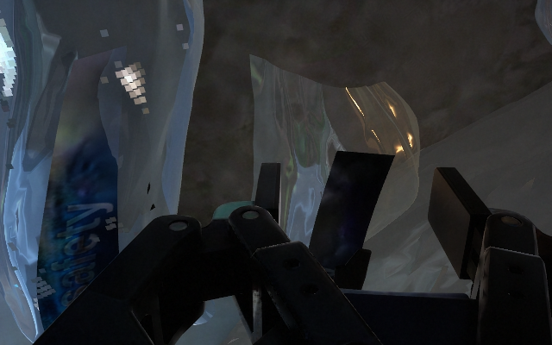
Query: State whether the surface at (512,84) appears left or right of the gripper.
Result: right
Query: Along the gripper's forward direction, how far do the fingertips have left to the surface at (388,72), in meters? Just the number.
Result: 0.020
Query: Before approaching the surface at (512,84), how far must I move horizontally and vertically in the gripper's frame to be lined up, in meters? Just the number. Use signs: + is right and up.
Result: (0.064, 0.031)
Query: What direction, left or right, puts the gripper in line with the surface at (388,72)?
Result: right
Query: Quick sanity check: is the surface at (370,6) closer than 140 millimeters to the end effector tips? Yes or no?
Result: Yes
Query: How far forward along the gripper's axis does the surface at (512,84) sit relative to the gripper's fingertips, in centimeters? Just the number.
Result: 2.9
